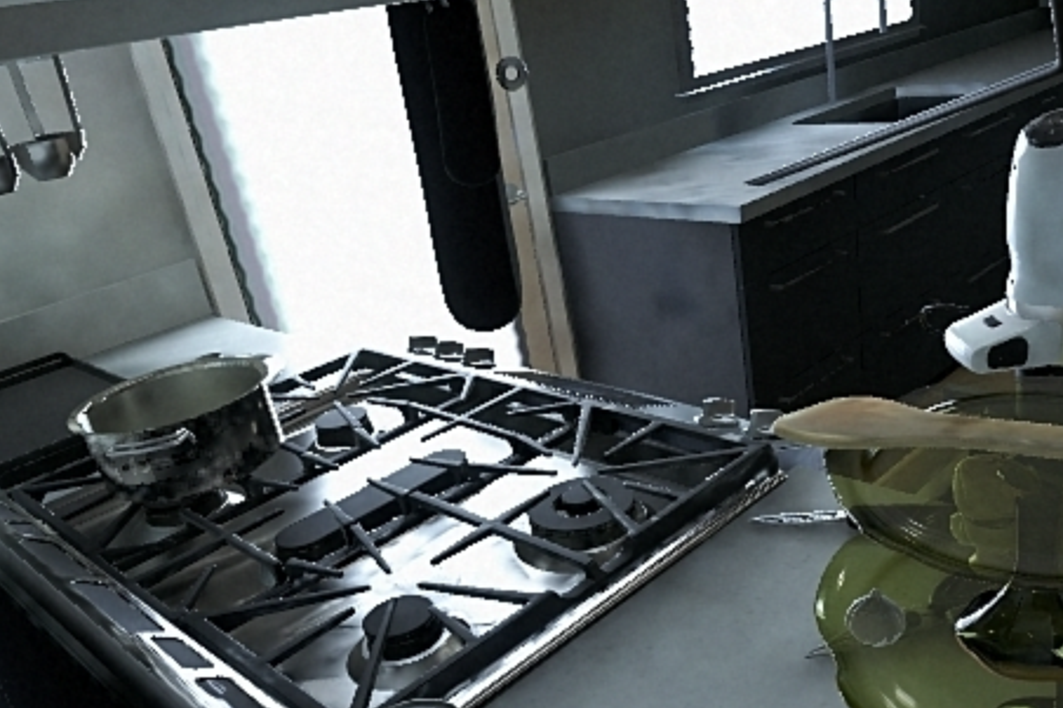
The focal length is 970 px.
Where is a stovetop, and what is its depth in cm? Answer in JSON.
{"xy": [523, 622], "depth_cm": 78.6}
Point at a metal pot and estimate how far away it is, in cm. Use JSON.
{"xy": [201, 424], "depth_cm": 105.3}
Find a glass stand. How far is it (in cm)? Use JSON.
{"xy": [1052, 532], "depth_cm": 46.8}
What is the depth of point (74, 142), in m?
1.100
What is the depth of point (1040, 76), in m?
1.522
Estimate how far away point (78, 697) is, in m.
1.026
